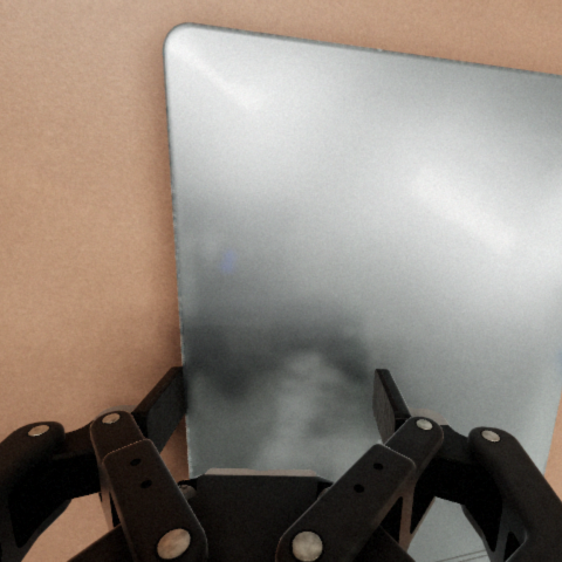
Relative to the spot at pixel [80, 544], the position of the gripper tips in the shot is higher.
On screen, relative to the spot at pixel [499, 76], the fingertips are lower.
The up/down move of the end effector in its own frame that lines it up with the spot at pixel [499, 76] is 136 millimetres up.
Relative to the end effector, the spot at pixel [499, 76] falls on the right.
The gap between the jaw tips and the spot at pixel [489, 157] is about 141 millimetres.
